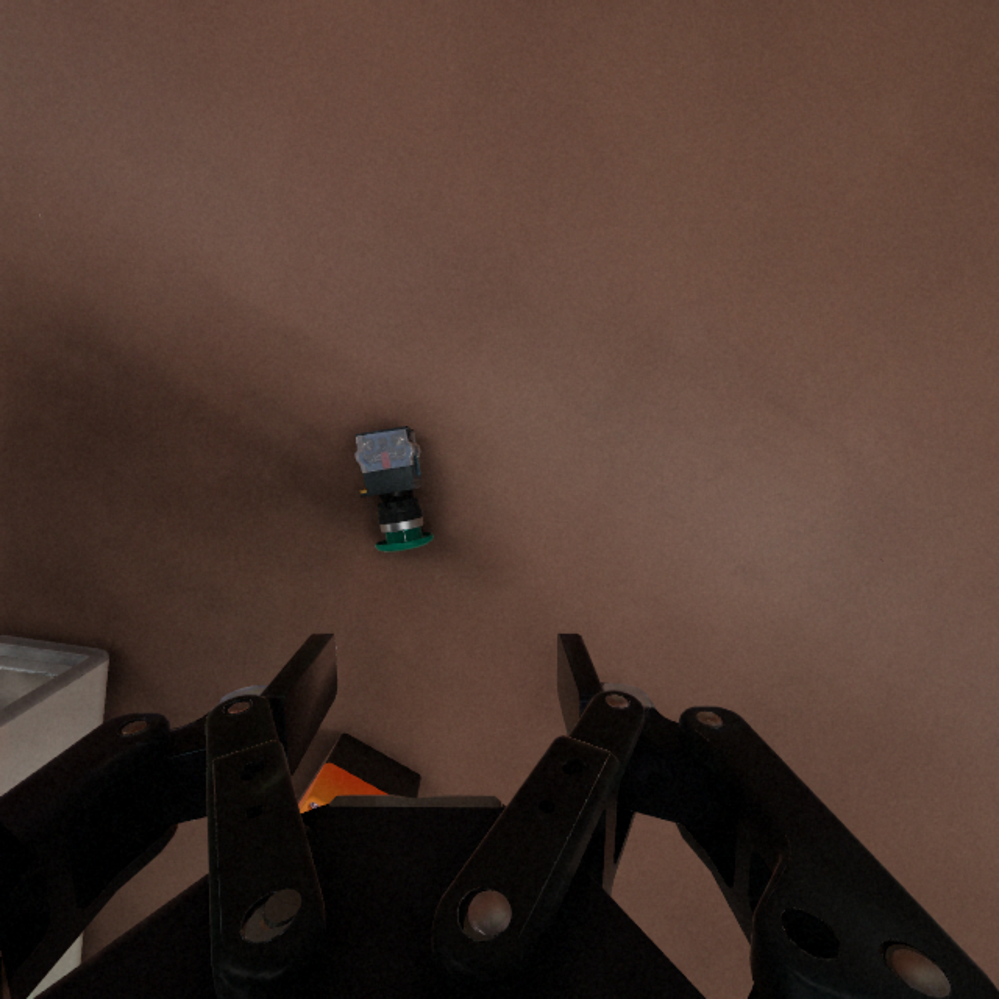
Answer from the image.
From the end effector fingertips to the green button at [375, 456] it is 16.9 cm.
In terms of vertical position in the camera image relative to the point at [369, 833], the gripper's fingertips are further up.
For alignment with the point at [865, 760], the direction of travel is right.
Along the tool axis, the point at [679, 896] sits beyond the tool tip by 17.1 cm.
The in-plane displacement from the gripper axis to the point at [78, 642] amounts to 29.0 cm to the left and 8.0 cm down.
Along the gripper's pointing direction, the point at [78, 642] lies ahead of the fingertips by 17.8 cm.
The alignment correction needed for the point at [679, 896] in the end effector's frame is 16.6 cm to the right and 30.0 cm down.
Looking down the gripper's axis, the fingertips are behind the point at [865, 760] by 17.0 cm.
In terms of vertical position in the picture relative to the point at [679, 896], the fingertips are further up.
